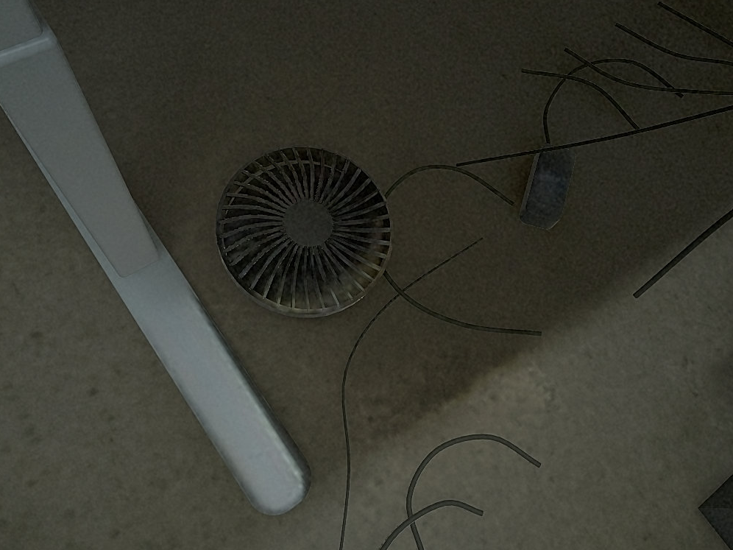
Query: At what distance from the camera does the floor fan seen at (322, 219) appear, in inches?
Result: approx. 26.6 inches
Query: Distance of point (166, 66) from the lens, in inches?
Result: approx. 32.5 inches
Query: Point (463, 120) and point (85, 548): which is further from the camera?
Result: point (463, 120)
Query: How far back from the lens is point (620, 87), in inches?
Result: approx. 36.7 inches
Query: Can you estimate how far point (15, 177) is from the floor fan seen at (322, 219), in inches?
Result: approx. 15.7 inches
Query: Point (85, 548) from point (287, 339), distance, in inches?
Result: approx. 11.8 inches
